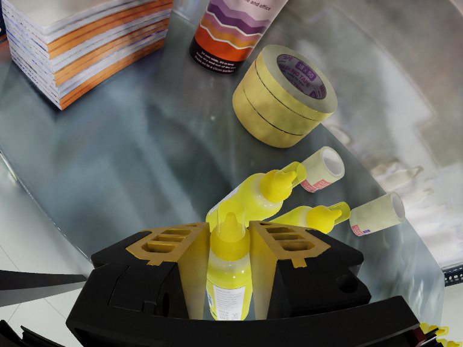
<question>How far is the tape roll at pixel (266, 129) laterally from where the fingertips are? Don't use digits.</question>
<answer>right four centimetres</answer>
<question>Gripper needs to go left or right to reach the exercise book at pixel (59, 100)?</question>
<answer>left</answer>
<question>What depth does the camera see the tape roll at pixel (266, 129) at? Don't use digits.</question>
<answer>twenty-eight centimetres</answer>
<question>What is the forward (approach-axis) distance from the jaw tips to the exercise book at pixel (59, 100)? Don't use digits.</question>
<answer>ten centimetres</answer>
